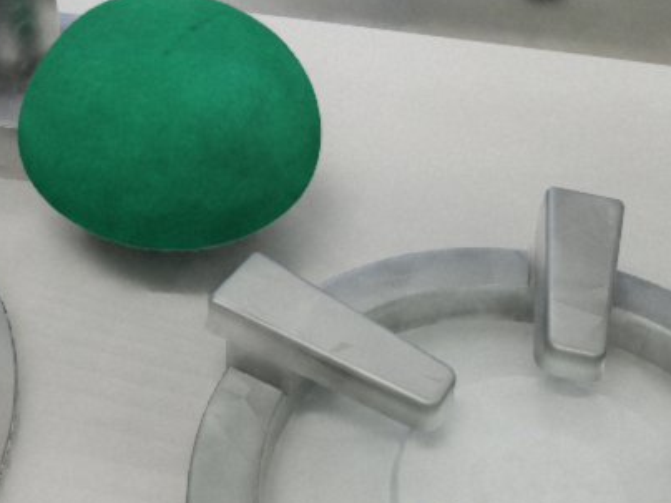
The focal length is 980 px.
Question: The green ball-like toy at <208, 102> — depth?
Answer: about 7.3 in

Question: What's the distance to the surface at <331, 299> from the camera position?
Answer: about 7.3 in

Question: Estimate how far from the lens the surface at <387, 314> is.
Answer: about 8.2 in

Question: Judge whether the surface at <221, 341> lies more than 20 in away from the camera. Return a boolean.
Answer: false

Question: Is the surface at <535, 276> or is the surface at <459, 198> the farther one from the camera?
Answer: the surface at <459, 198>

